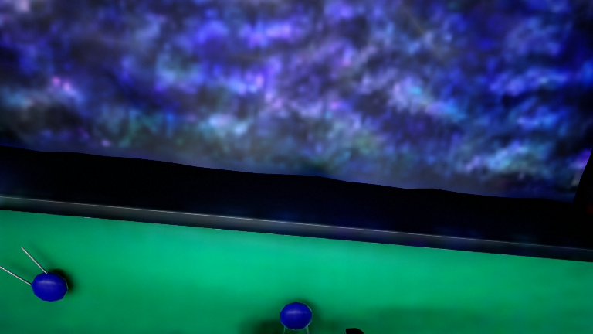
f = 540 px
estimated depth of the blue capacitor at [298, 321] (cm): 11.4
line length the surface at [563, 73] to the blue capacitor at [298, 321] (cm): 6.9
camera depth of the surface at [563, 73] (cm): 8.6
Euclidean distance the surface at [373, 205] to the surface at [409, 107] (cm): 1.8
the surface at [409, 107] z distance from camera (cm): 8.9
